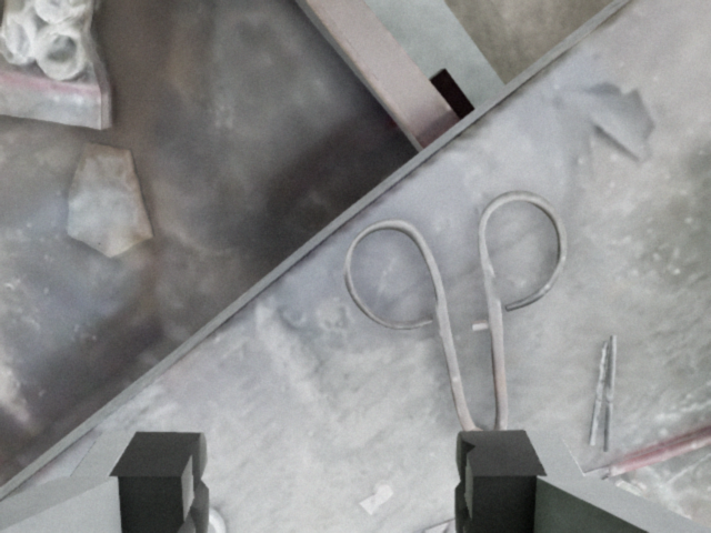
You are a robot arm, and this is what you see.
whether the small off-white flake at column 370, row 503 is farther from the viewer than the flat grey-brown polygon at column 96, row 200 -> No.
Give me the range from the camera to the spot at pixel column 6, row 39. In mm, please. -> 337 millimetres.
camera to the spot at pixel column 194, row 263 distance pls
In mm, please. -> 373 millimetres.
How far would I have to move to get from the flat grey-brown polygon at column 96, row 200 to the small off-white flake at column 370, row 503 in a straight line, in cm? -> 18.3 centimetres.
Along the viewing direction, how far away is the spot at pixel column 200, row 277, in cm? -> 37.4 centimetres.
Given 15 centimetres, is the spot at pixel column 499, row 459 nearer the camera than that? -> Yes.
